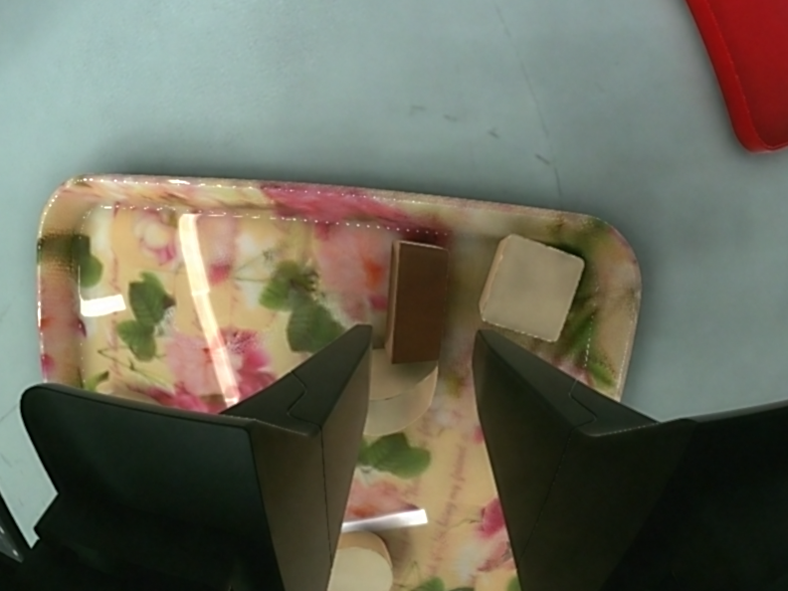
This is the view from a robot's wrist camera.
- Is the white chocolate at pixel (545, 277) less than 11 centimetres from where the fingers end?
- yes
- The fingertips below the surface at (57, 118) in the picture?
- yes
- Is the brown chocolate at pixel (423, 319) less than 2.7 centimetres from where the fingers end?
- yes
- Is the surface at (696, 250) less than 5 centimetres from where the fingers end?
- no
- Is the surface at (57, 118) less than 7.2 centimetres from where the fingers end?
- no
